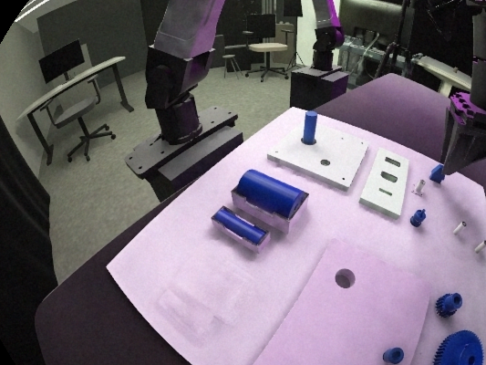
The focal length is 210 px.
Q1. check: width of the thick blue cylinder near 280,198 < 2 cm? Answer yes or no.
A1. No.

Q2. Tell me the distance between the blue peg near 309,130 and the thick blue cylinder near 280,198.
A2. 12.3 cm.

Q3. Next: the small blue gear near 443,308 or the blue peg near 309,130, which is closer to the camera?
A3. The small blue gear.

